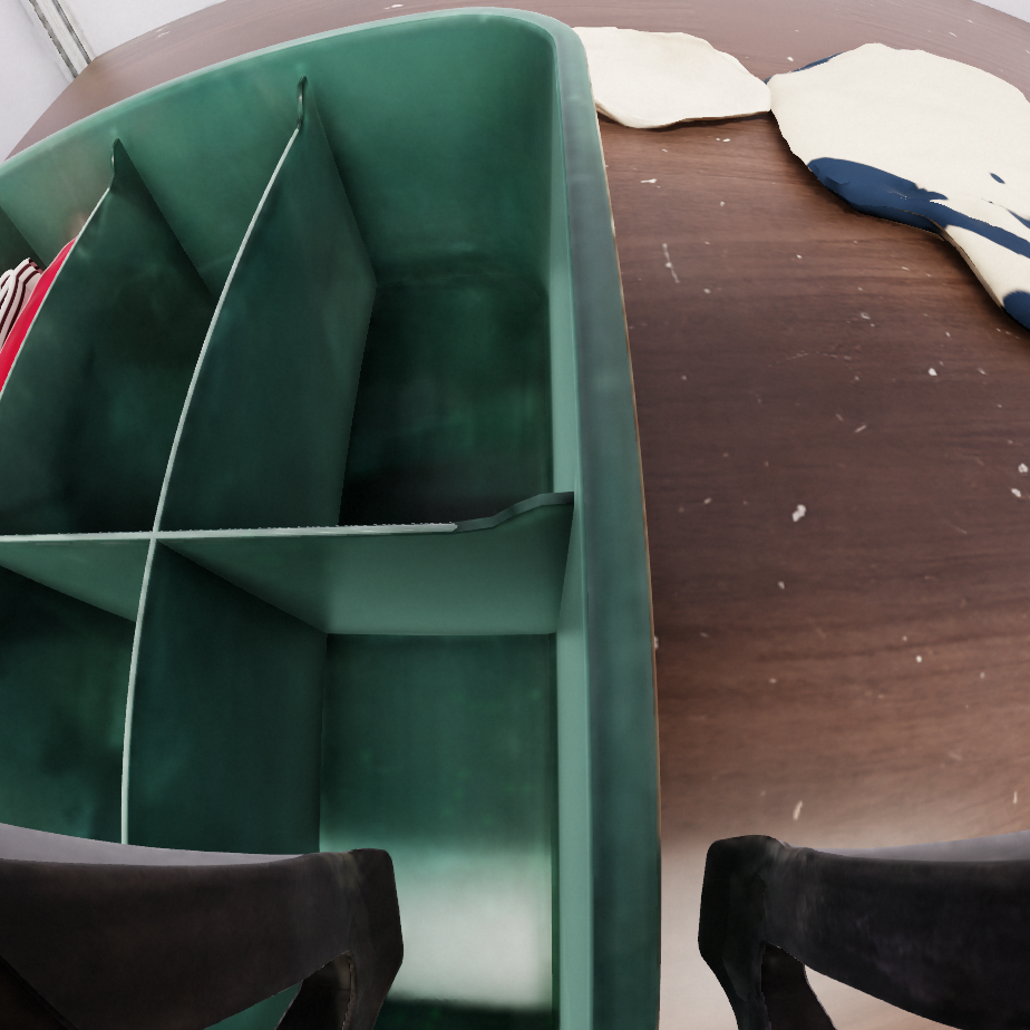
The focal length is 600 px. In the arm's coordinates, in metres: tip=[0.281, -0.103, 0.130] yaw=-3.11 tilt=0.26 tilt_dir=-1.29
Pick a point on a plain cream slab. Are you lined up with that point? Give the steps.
Plain cream slab: at (654, 98)
Where the gripper would land: (561, 849)
Gap right in the image ≈ 0.043 m
Gap up in the image ≈ 0.260 m
Image right, in the arm's axes = (cos(yaw), sin(yaw)) = (cos(-3.11), sin(-3.11)) = (-1.000, -0.032)
Image up, in the arm's axes = (-sin(yaw), cos(yaw)) = (0.032, -1.000)
Move = gap right × image right + gap up × image up = 0.043 × (-1.000, -0.032) + 0.260 × (0.032, -1.000) = (-0.035, -0.261) m
Goal = tip + move = (0.281, -0.103) + (-0.035, -0.261) = (0.246, -0.364) m
Distance to move = √((-0.035)² + (-0.261)²) = 0.263 m
Lined up (within 0.02 m)? 0.263 ≥ 0.02, so no
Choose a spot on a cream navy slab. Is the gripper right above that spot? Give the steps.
Cream navy slab: at (920, 149)
Where the gripper would land: (561, 849)
Gap right in the image ≈ 0.153 m
Gap up in the image ≈ 0.228 m
Image right, in the arm's axes = (cos(yaw), sin(yaw)) = (cos(-3.11), sin(-3.11)) = (-1.000, -0.032)
Image up, in the arm's axes = (-sin(yaw), cos(yaw)) = (0.032, -1.000)
Move = gap right × image right + gap up × image up = 0.153 × (-1.000, -0.032) + 0.228 × (0.032, -1.000) = (-0.146, -0.233) m
Goal = tip + move = (0.281, -0.103) + (-0.146, -0.233) = (0.135, -0.336) m
Distance to move = √((-0.146)² + (-0.233)²) = 0.275 m
Lined up (within 0.02 m)? 0.275 ≥ 0.02, so no
